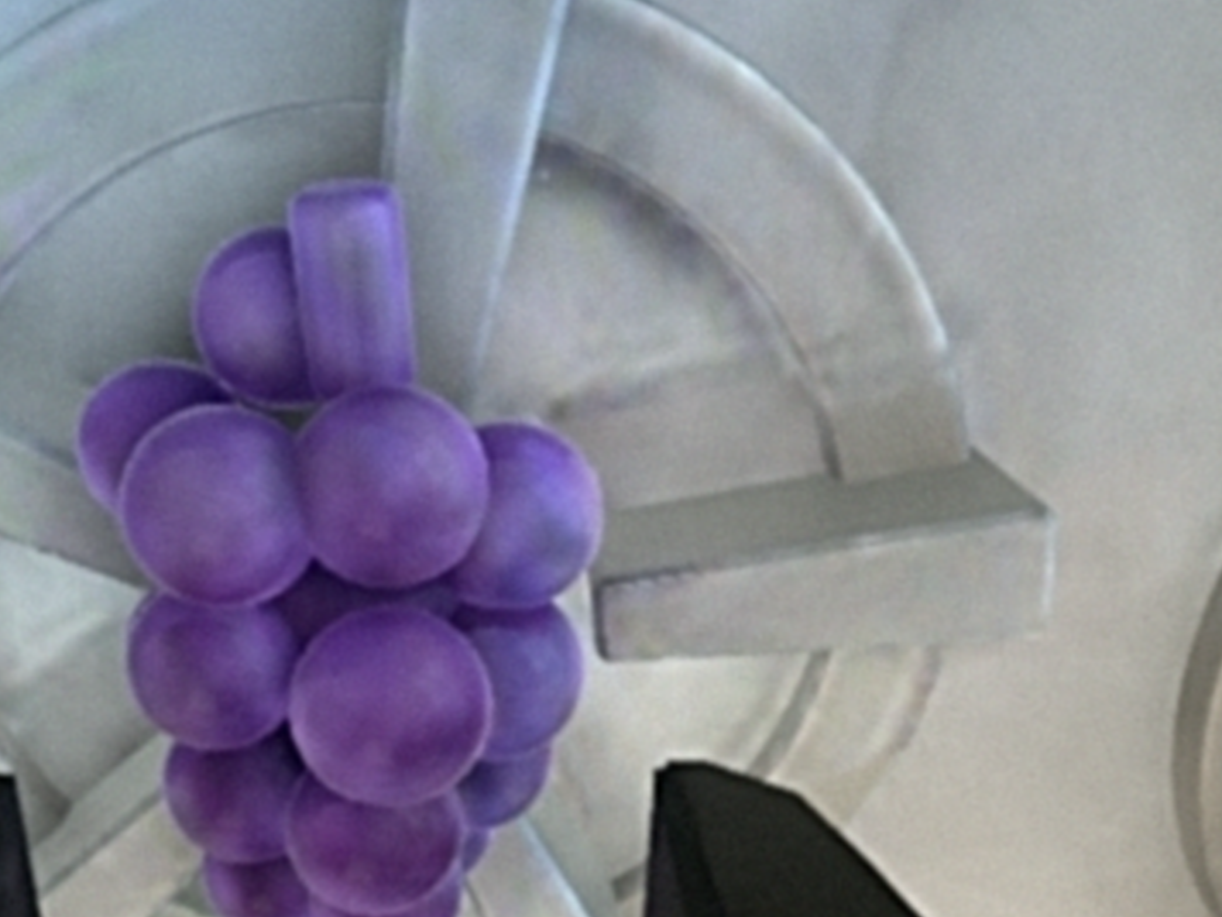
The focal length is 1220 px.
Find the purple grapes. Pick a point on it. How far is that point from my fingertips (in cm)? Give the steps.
Where the fingertips would meet: at (342, 858), depth ≈ 10.8 cm
Purple grapes: at (358, 795), depth ≈ 9.9 cm
Ahead = object depth − fingertip depth = 9.9 − 10.8 = -0.9 cm
Right of the fingertips ≈ 0.2 cm
Down from the fingertips ≈ -0.7 cm
Straight-line distance = √(ahead² + right² + down²) = √((-0.9)² + 0.2² + (-0.7)²) = 1.2 cm
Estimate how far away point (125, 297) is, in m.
0.13
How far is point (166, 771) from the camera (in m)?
0.11
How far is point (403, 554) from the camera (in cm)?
9.6
